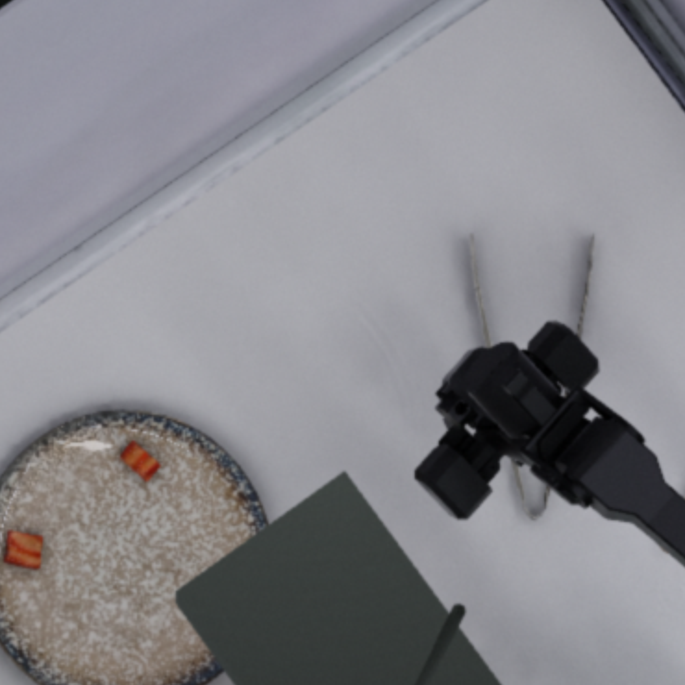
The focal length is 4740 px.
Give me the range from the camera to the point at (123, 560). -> The point at (123, 560) has a depth from the camera of 4.4 meters.
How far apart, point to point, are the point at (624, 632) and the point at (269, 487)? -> The estimated distance from the point at (269, 487) to the point at (624, 632) is 0.4 meters.
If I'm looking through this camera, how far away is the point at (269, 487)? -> The distance from the camera to the point at (269, 487) is 4.4 meters.
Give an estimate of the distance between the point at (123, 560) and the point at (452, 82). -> The real-world distance between the point at (123, 560) and the point at (452, 82) is approximately 0.5 meters.
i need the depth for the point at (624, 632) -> The point at (624, 632) sits 4.4 meters from the camera.
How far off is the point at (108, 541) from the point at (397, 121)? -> The distance of the point at (397, 121) from the point at (108, 541) is about 0.5 meters.
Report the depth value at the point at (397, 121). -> Judging by eye, the point at (397, 121) is 4.5 meters from the camera.
